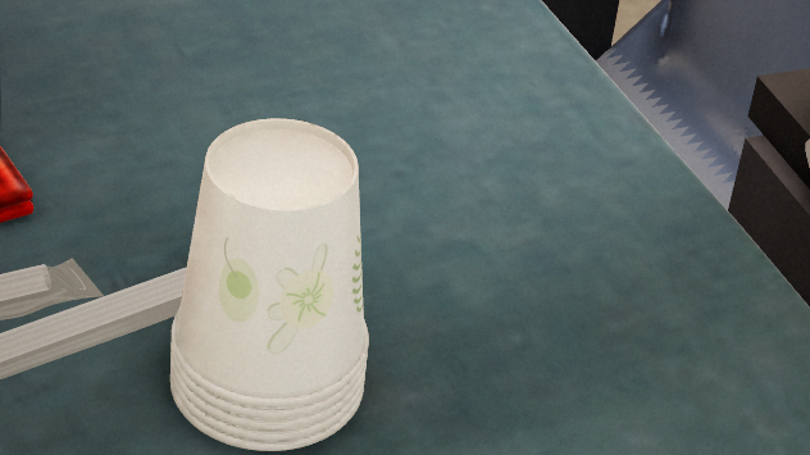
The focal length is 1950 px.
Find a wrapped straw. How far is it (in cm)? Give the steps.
Pixel: (103, 310)
Edge pixels: (86, 302), (100, 343)
Size in pixels = sqrt((100 - 86)^2 + (343 - 302)^2) = 43 px
Physical size ≈ 1.7 cm
Distance = focal length * physical size / size in pixels = 1950 * 1.7 / 43 = 77.1 cm
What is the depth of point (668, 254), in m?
0.815
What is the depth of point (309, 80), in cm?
88.7
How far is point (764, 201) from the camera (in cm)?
88.6
